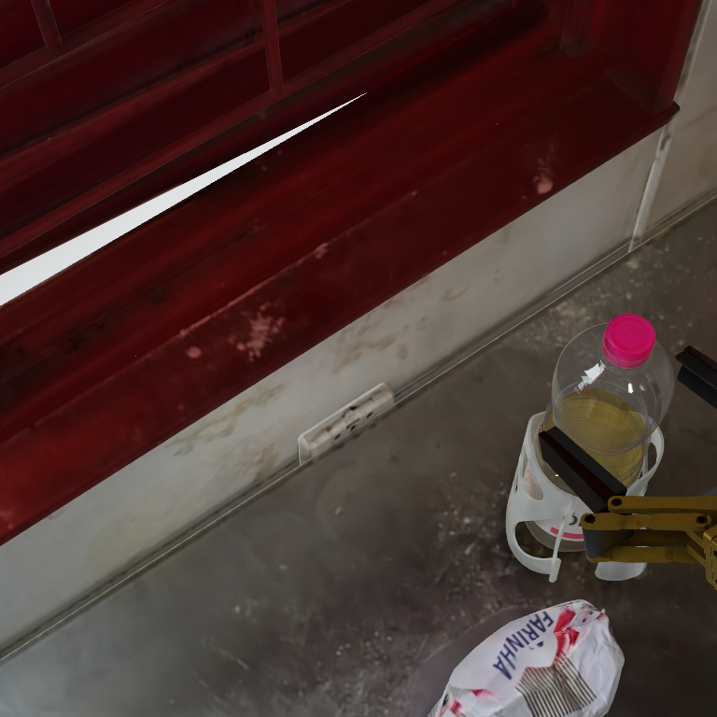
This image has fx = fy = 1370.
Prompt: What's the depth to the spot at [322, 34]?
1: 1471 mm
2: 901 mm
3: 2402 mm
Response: 2

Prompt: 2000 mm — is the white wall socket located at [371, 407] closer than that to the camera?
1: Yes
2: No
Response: 1

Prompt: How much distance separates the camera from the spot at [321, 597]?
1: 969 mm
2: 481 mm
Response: 1

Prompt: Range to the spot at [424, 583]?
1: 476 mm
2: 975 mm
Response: 2

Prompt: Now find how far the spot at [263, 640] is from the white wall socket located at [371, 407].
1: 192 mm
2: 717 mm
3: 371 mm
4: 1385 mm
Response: 1

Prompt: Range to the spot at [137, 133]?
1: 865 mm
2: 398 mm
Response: 1

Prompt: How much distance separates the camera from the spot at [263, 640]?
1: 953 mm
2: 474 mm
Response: 1

